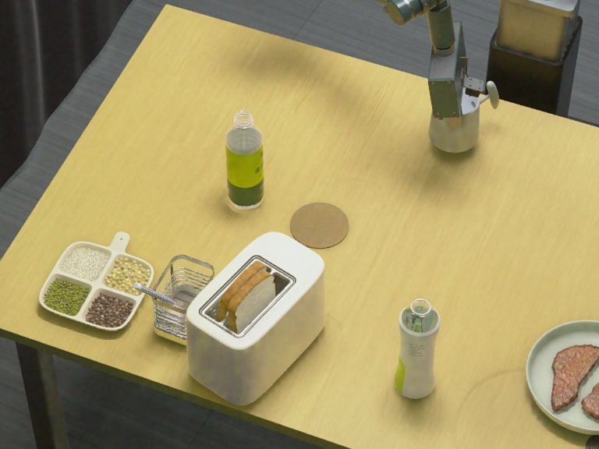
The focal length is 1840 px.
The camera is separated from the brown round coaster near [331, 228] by 3.1 m.
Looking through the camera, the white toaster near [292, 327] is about 2.9 m away.
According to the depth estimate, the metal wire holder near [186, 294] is 3.0 m from the camera.
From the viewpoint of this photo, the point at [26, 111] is 4.1 m away.
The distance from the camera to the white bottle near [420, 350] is 2.8 m.
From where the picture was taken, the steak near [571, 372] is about 2.9 m away.
